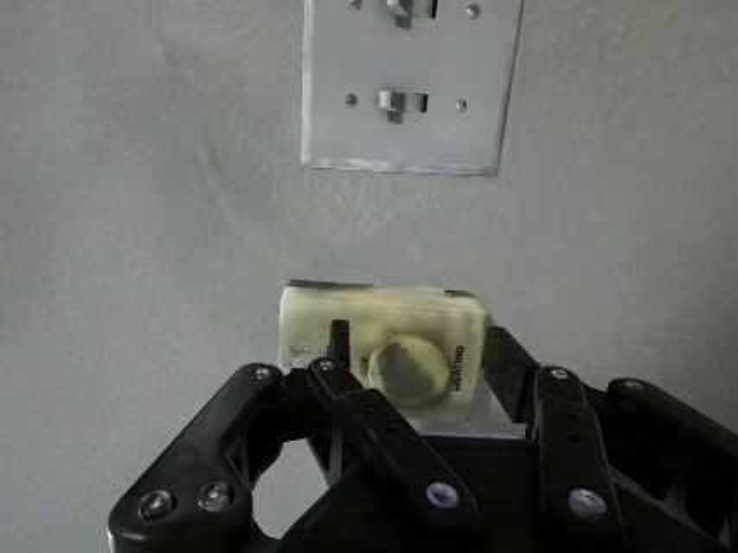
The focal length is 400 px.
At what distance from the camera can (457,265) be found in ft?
0.821

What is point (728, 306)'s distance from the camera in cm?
26.9

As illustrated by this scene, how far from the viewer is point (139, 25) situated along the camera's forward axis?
0.203m

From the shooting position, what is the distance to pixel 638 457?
0.126 meters

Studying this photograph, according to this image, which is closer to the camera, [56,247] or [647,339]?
[56,247]

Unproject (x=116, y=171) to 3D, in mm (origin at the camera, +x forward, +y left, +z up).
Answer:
(223, 148, 61)

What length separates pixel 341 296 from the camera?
22.1 centimetres

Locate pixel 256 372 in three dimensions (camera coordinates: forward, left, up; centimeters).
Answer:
(11.2, 3.2, -2.7)

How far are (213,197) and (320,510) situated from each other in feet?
0.656

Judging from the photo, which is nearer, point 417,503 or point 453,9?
point 417,503

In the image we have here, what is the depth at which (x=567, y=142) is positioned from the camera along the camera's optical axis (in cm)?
23.3

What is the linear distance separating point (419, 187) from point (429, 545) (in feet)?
0.641

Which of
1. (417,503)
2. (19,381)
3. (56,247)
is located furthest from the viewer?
(19,381)

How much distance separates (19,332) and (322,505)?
0.920ft

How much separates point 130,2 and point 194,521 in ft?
0.813

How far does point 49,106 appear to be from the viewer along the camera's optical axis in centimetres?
21.1

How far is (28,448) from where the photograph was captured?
0.890ft
